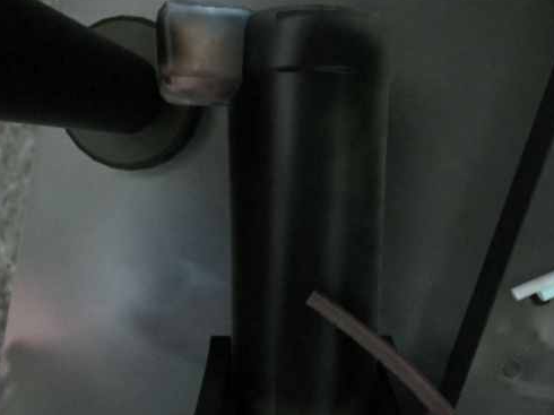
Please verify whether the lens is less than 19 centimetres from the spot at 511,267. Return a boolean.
True
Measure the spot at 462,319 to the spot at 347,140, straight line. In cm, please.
9.6 centimetres
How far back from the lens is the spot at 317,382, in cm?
9.5 centimetres
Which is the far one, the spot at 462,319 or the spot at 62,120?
The spot at 462,319
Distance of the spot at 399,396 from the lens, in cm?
9.8 centimetres
